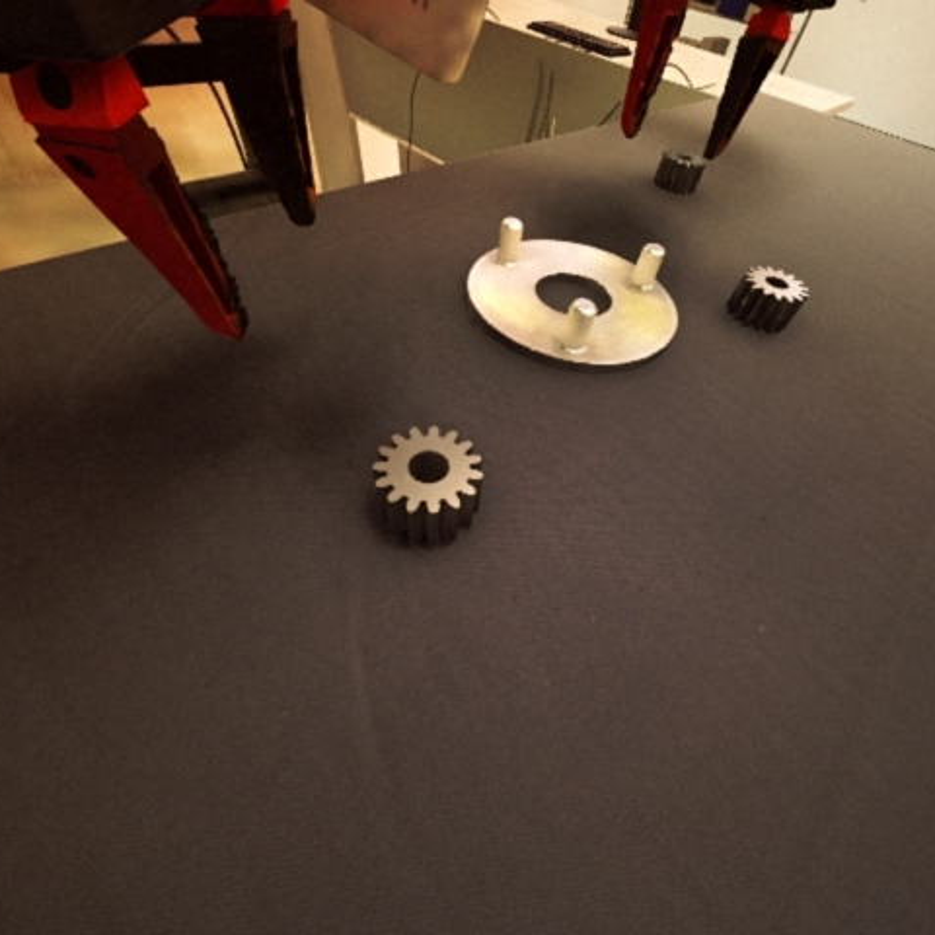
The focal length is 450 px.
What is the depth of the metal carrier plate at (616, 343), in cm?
28.7
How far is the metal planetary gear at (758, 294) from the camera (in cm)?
29.3
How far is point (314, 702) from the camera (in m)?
0.14
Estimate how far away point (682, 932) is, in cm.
12.0
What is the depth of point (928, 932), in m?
0.13
